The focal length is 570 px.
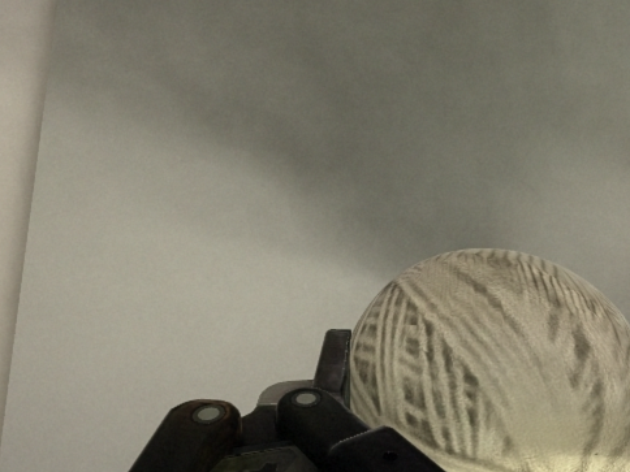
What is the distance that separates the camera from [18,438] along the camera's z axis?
276 millimetres

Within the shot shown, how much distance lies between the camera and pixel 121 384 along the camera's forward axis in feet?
0.862

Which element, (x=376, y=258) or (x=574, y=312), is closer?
(x=574, y=312)

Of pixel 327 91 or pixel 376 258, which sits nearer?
pixel 327 91

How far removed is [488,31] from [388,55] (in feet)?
0.115

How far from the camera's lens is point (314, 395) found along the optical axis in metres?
0.117

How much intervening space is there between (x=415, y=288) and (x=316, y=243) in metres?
0.097

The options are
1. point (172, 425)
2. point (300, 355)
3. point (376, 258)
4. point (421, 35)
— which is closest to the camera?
point (172, 425)

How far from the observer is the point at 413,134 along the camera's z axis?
208mm

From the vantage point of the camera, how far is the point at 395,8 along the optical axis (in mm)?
186

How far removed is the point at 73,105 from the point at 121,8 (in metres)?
0.037

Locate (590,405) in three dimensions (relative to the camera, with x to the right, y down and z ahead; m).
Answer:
(0.056, 0.035, 0.113)

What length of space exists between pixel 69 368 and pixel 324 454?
0.191 metres

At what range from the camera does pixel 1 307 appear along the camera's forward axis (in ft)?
0.821

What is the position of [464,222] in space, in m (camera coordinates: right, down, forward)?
(0.060, -0.005, 0.227)

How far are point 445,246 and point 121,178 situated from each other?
0.127 meters

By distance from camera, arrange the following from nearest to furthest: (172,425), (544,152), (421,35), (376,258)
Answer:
(172,425) < (421,35) < (544,152) < (376,258)

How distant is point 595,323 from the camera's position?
121 millimetres

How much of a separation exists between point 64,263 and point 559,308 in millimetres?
185

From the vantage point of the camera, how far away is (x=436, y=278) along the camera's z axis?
134 mm

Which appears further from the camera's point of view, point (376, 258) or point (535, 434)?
point (376, 258)

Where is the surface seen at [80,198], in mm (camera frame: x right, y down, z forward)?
(-84, -14, 217)

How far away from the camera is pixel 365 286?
24.1 cm
